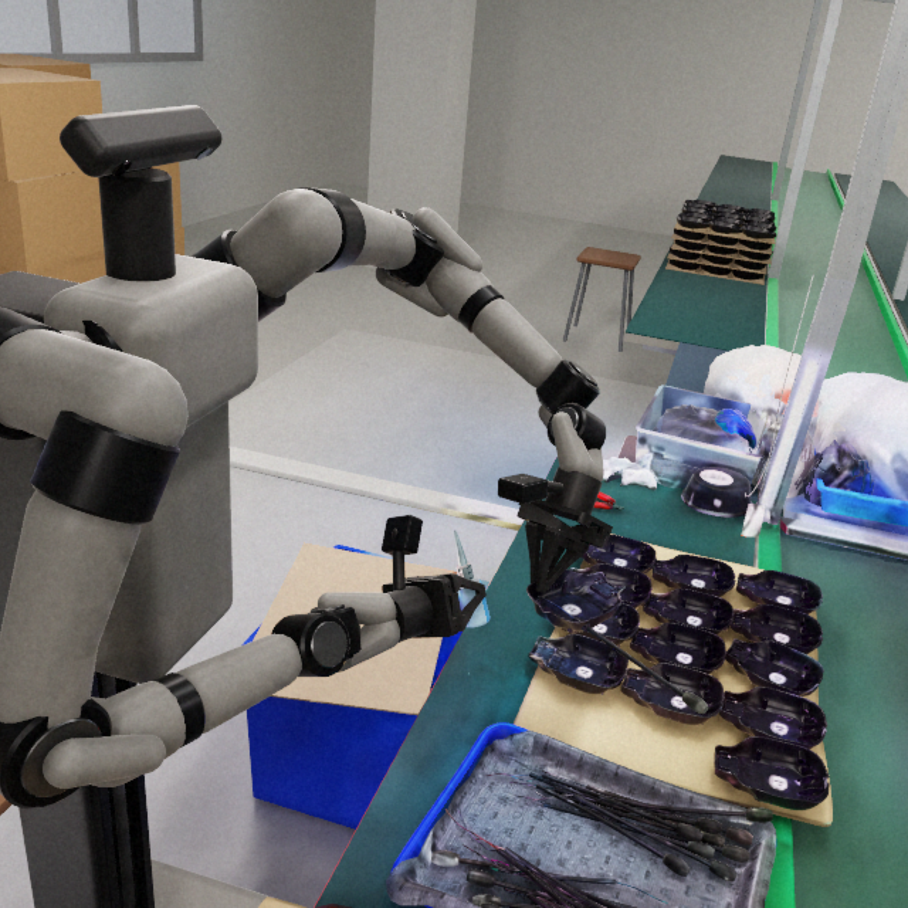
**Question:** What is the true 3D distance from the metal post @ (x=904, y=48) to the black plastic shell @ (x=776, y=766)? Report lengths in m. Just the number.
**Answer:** 1.01

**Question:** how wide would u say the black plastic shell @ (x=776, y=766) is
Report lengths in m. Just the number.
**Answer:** 0.13

